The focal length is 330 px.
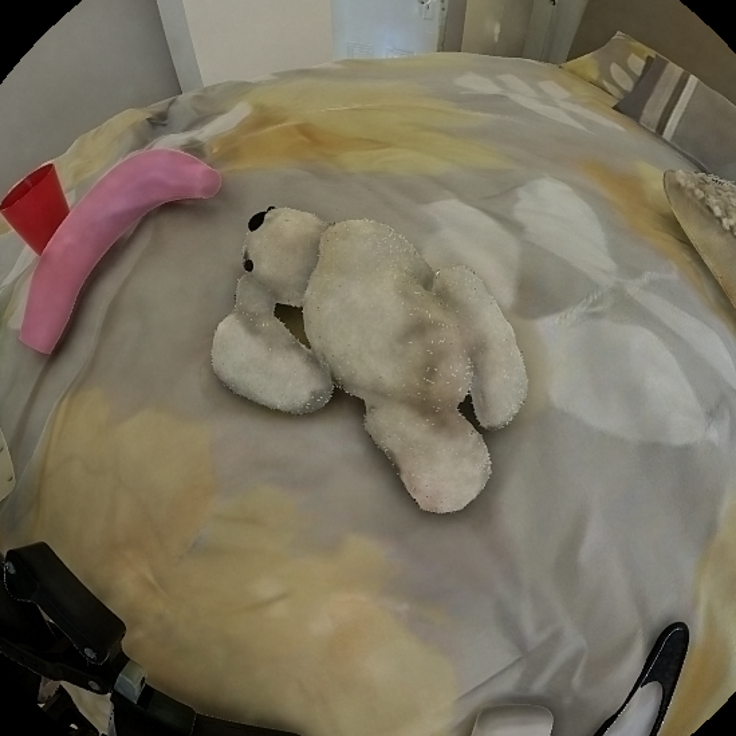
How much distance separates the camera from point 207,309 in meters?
0.213

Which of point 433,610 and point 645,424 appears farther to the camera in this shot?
point 645,424

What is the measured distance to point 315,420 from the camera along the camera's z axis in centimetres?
17.2

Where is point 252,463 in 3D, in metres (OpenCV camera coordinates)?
(-0.061, 0.050, 0.161)

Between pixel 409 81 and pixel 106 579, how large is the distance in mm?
746

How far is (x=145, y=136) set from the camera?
340mm

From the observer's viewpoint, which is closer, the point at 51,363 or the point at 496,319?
the point at 496,319

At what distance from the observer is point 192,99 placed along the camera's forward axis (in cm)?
39.3

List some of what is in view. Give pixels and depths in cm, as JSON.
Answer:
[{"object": "white remote", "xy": [489, 721], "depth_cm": 9.3}, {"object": "grey striped pillow", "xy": [633, 106], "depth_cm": 46.0}, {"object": "cream plush bear", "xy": [444, 321], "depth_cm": 13.8}]

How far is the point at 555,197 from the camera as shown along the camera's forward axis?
25.6 cm

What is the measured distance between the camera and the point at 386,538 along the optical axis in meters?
0.161

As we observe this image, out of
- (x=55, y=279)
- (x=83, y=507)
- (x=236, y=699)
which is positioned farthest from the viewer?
(x=55, y=279)

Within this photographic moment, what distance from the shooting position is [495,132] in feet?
1.048

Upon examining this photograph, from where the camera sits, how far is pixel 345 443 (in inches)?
6.72

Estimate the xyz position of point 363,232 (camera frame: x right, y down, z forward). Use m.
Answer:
(-0.002, -0.062, 0.142)

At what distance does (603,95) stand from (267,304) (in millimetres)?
1177

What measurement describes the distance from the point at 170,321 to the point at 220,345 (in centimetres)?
7.9

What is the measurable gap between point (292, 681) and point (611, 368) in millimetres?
272
